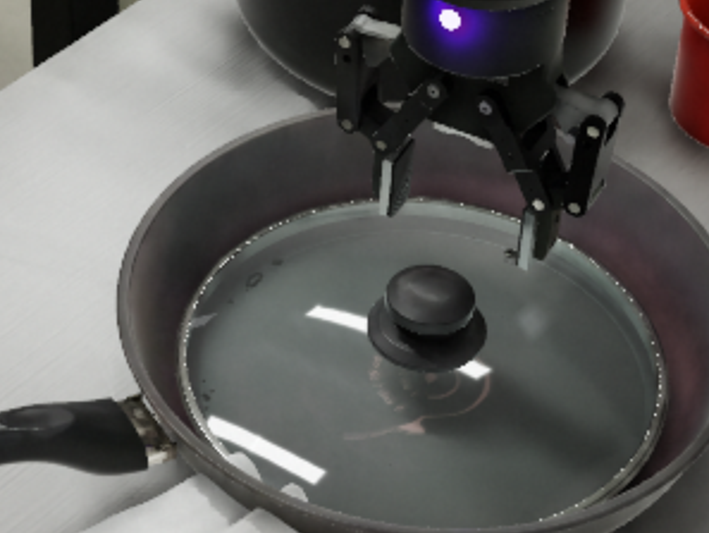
- Using depth, how far is pixel <660, 32> from pixel <705, 350>? Roughly is fine. Use a full sentence.
- The Euclidean distance from pixel <660, 32> to pixel <705, 350> measures 1 ft.
- Is the distance from the camera to pixel <344, 127> smaller than the distance from the camera to pixel <660, 32>?
- yes
- If you measured straight from pixel <56, 271> to pixel <645, 209> with a ruler, what would you get? Roughly is fine. Use a full sentence.
- distance from pixel <56, 271> to pixel <645, 209> is roughly 1 ft
- What depth does the camera see pixel <705, 350> at? Roughly is fine. Use a full sentence.
- Relative to the camera, pixel <705, 350> sits at a depth of 4 ft.
- Give the depth of pixel <385, 17> relative to the camera. Roughly is fine. Use a full sentence.
- By my estimate, pixel <385, 17> is 4 ft from the camera.
- Give me the depth of pixel <481, 182>. Roughly is fine. Use a full sentence.
- The depth of pixel <481, 182> is 4 ft.
- What is the distance between the camera and pixel <56, 271>? Roughly is fine. Use a full sentence.
- The range from the camera to pixel <56, 271> is 4 ft.
